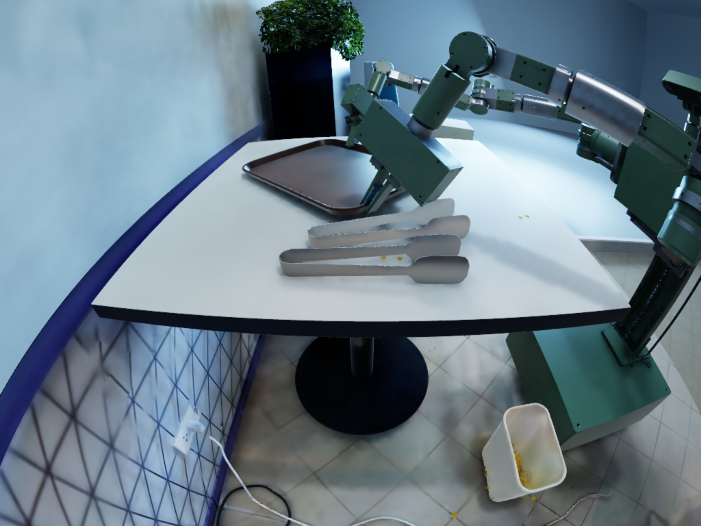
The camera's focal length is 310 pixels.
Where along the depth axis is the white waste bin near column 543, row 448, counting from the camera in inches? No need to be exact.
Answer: Around 25 inches
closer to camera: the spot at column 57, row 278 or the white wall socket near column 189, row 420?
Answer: The spot at column 57, row 278
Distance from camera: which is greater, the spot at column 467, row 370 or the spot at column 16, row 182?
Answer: The spot at column 467, row 370
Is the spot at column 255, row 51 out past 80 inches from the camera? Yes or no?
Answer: No
